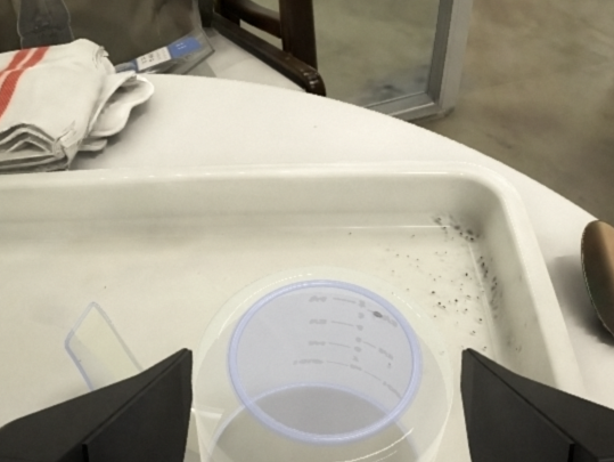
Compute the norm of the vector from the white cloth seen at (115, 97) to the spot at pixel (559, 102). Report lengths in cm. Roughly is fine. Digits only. 172
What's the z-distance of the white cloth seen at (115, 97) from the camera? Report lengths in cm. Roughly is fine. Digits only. 37
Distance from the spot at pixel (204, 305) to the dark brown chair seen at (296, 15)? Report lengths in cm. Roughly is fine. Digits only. 52
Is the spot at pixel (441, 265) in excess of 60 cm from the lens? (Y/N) N
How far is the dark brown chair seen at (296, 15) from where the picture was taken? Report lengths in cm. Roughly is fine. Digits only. 69
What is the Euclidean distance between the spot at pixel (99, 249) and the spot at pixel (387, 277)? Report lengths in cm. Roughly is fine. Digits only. 14
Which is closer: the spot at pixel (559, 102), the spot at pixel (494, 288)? spot at pixel (494, 288)
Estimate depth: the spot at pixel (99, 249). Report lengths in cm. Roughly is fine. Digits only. 29
